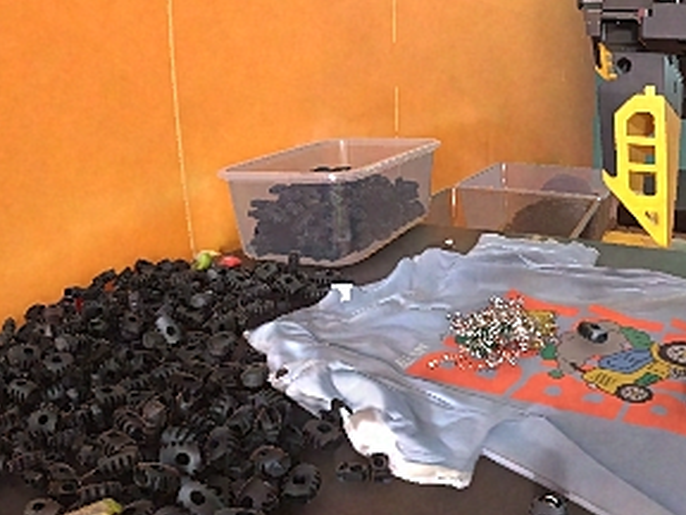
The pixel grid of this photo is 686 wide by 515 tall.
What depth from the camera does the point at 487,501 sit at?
0.24 meters

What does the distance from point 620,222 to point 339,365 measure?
1480mm

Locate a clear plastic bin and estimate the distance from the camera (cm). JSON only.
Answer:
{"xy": [377, 203], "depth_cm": 56.0}

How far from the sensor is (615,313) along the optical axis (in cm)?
40.2

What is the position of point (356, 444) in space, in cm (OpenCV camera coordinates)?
(0.5, 9.0, 28.3)

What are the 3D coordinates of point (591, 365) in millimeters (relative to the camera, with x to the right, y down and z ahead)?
(148, 64, 335)

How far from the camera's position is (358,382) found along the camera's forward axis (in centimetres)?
30.3

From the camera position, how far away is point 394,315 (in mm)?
412

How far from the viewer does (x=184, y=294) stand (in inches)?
18.10

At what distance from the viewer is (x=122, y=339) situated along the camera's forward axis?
41.9cm

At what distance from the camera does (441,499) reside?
24.3 centimetres

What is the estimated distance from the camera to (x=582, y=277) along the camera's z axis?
45.2 cm
